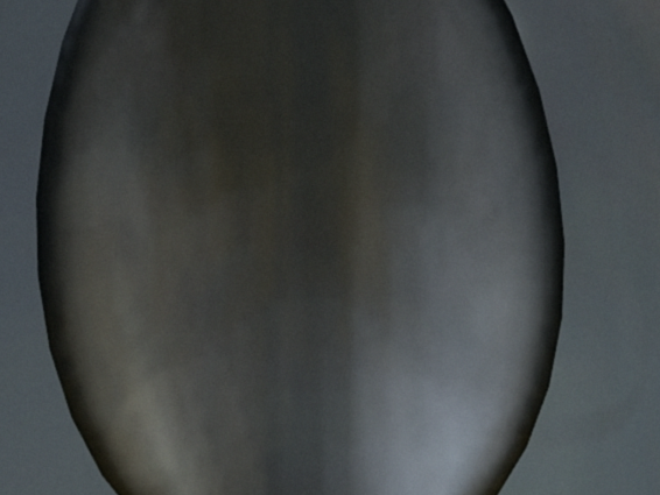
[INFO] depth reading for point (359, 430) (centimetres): 8
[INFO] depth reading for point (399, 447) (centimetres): 8
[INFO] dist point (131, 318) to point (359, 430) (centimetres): 2
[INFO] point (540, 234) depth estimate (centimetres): 7
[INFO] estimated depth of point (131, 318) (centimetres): 8
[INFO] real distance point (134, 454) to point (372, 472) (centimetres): 2
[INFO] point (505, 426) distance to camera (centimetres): 8
